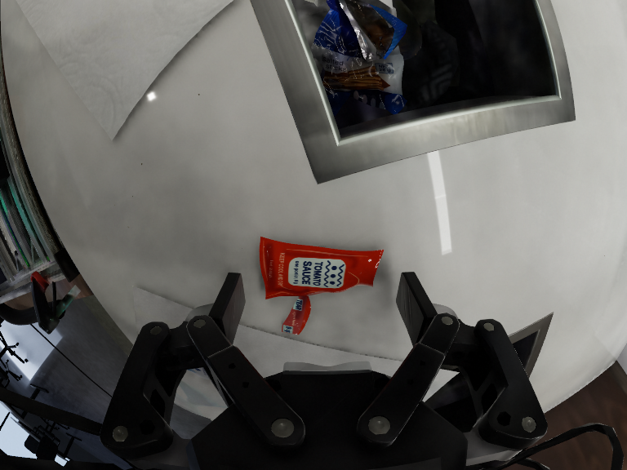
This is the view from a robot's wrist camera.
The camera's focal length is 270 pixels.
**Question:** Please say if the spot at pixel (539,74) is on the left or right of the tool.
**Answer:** Right, that's it.

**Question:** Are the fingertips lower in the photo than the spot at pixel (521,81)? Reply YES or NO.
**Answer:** YES.

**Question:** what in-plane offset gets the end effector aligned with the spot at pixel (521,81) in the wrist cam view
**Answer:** 149 mm right and 132 mm up.

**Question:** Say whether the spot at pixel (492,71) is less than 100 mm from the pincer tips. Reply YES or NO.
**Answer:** NO

